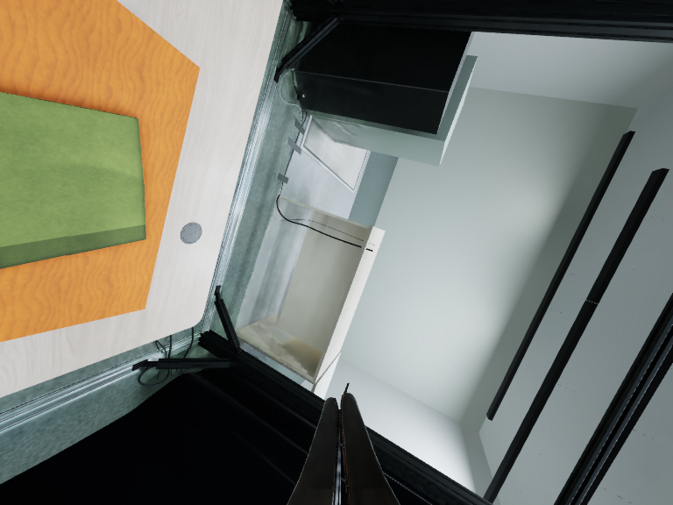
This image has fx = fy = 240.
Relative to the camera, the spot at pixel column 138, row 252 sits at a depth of 33.2 centimetres.
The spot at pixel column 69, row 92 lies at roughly 22.5 centimetres from the camera.
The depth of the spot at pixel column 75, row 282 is 28.0 centimetres.
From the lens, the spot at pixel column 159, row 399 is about 137.0 centimetres away.
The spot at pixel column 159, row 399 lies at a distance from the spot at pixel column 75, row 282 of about 153.9 centimetres.
